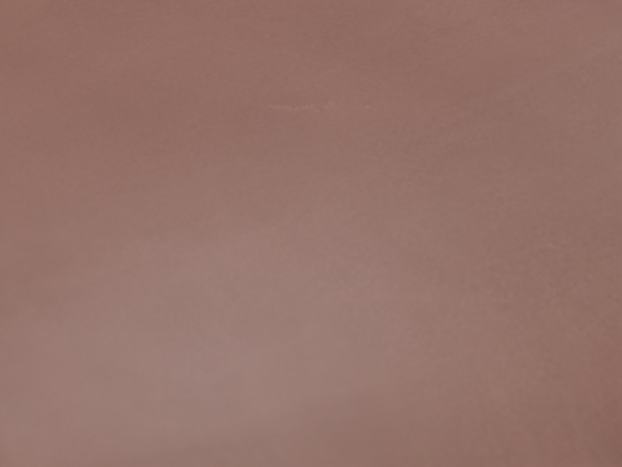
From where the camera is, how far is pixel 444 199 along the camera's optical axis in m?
0.484

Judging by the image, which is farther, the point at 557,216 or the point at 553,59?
the point at 553,59

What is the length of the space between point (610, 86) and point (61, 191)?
0.418 meters

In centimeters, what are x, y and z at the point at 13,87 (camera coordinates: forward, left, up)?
(53.5, 23.2, 11.3)

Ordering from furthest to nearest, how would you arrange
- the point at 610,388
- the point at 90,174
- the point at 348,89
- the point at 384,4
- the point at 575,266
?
1. the point at 384,4
2. the point at 348,89
3. the point at 90,174
4. the point at 575,266
5. the point at 610,388

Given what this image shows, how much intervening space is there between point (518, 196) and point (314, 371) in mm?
191

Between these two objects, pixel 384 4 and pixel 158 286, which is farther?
pixel 384 4

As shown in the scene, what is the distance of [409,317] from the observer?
1.456 feet

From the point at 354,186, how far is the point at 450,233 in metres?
0.075

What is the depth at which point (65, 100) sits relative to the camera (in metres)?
0.528

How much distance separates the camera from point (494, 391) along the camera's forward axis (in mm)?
421

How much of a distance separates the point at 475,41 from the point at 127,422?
0.386m

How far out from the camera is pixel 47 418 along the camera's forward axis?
41.7cm

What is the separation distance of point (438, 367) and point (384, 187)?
0.134 meters

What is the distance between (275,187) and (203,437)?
0.178 m

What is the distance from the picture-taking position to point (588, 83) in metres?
0.529

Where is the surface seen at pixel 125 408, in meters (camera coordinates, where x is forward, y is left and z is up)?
(0.419, 0.113, -0.107)

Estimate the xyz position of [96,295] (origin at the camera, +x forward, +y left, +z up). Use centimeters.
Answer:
(45.4, 14.2, -4.1)

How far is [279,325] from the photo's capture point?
0.442 m

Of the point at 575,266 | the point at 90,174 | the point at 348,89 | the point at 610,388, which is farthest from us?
the point at 348,89

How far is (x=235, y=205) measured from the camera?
19.05 inches

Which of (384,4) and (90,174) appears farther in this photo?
(384,4)

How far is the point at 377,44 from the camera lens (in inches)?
21.65
